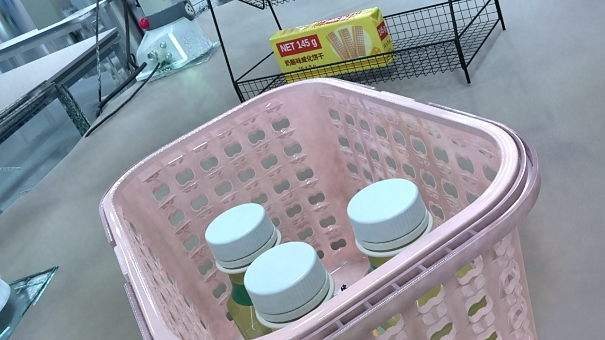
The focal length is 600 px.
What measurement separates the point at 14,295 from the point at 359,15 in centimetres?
60.7

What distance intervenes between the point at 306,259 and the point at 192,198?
21.4cm

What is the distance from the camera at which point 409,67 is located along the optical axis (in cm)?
91.0

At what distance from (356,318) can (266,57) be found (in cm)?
87.8

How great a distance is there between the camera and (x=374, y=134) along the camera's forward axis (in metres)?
0.42

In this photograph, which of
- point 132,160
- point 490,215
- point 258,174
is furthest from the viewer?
point 132,160

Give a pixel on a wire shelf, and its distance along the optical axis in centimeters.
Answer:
[236,87], 98.5 centimeters

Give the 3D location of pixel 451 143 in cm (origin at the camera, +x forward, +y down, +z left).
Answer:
(32.9, -1.4, -8.2)

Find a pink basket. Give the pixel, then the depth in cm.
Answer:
(500,248), 26.6 cm

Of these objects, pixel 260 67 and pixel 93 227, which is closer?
pixel 93 227

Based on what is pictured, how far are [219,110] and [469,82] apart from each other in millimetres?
493

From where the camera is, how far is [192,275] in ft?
1.56

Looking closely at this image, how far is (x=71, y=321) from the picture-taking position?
64.6cm

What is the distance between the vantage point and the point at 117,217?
37.8cm

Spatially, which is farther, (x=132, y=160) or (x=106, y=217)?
(x=132, y=160)

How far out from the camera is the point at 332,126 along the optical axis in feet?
1.56

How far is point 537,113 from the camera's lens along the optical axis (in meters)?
0.64

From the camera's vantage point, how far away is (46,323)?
664 millimetres

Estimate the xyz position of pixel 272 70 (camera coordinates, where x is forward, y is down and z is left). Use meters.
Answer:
(1.190, -0.198, 0.060)
